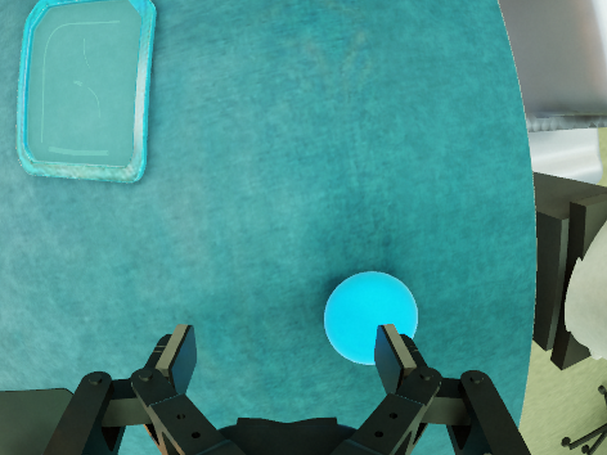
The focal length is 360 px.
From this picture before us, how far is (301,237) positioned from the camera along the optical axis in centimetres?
24.5

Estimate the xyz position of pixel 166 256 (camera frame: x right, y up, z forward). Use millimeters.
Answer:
(-97, -22, 243)

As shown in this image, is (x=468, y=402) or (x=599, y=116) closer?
(x=468, y=402)

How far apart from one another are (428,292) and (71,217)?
0.915 feet

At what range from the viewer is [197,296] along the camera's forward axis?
0.252m

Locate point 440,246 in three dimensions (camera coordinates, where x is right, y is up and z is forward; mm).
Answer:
(102, -15, 254)

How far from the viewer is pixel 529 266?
0.265 m

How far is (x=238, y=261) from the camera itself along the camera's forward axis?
0.247 metres

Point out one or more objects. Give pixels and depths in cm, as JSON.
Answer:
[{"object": "clear blue plastic lid", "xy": [104, 77], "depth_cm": 20.4}]

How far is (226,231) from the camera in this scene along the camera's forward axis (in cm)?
24.1

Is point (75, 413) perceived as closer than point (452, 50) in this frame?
Yes

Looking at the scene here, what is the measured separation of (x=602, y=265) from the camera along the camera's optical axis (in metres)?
0.228

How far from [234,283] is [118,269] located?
0.090m

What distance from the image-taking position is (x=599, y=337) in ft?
0.749

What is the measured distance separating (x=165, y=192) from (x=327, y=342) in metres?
0.164

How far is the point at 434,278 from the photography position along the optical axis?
260 millimetres

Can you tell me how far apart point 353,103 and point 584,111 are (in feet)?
0.843
